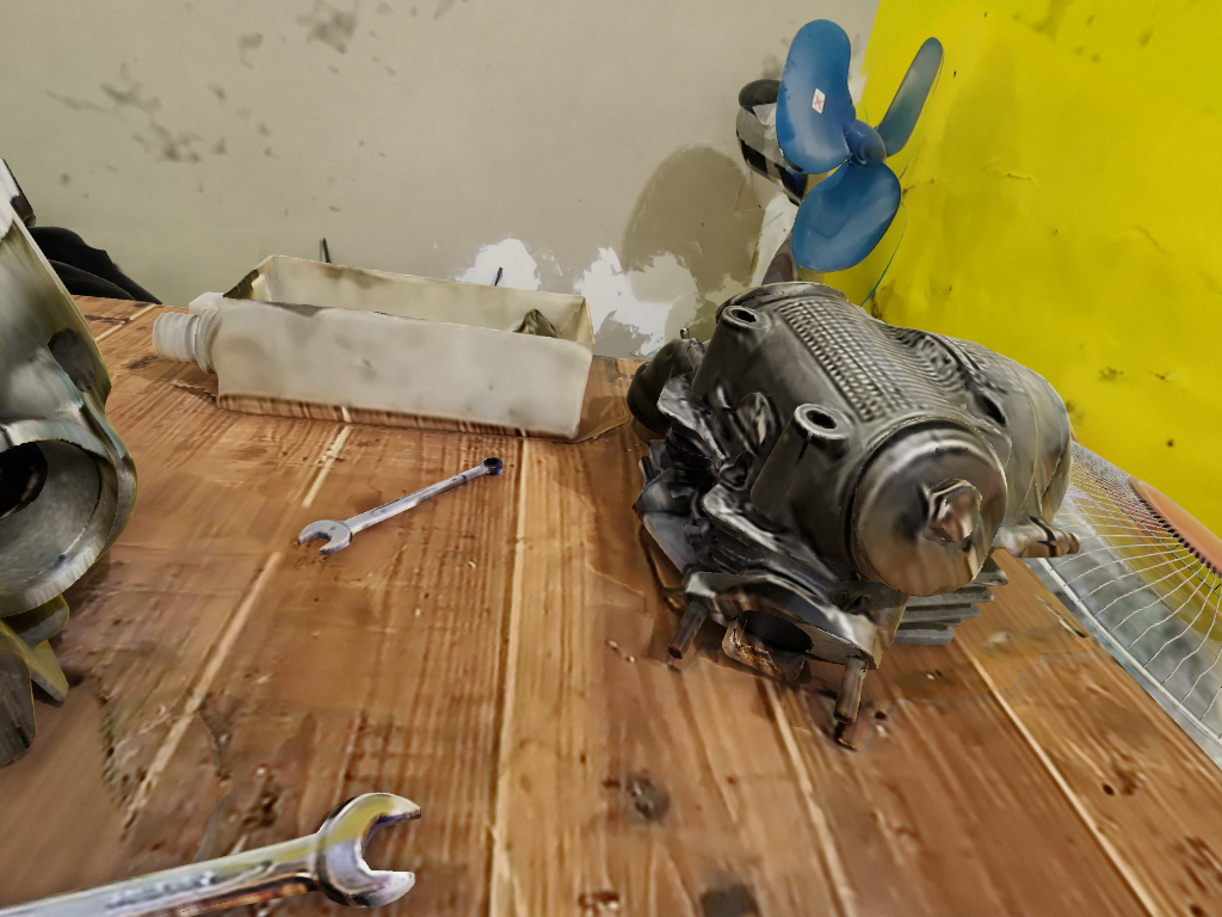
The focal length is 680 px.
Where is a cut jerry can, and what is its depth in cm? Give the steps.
Location: (395, 354)
Edges: (155, 322), (589, 370)
Span in pixels = √((589 − 155)² + (370 − 322)²) = 437 px
Real span ≈ 23.6 cm
Distance from the camera = focal length × real span ÷ span in pixels = 680 × 23.6 ÷ 437 = 36.7 cm
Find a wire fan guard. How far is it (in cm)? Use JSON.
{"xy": [1174, 518], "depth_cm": 56.6}
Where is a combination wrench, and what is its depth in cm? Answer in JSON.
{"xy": [248, 873], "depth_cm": 16.8}
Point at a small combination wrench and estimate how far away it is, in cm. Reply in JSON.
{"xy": [488, 467], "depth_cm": 34.8}
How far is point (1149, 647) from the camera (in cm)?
51.1
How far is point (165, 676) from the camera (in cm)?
22.0
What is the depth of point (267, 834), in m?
0.182
